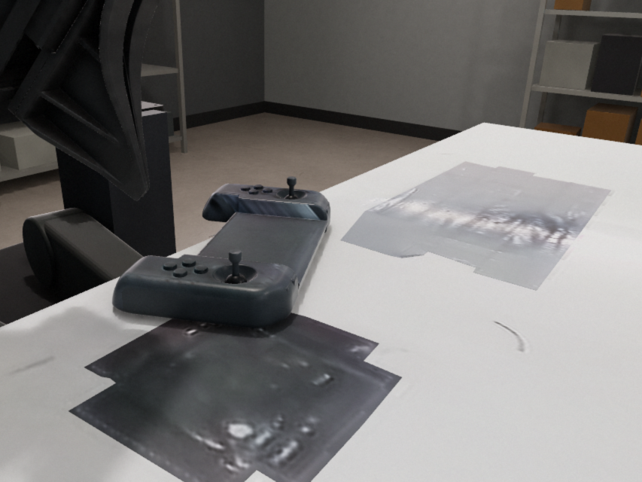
3D distance between the black controller seen at [247, 291] and the surface at [199, 438] - 10.6 centimeters.
the black controller seen at [247, 291] distance from lens - 36.3 centimeters.
depth to the surface at [34, 411] - 29.3 centimeters.
estimated depth of the surface at [588, 272] - 47.2 centimeters.
the surface at [23, 263] vs the surface at [406, 404] closest - The surface at [406, 404].
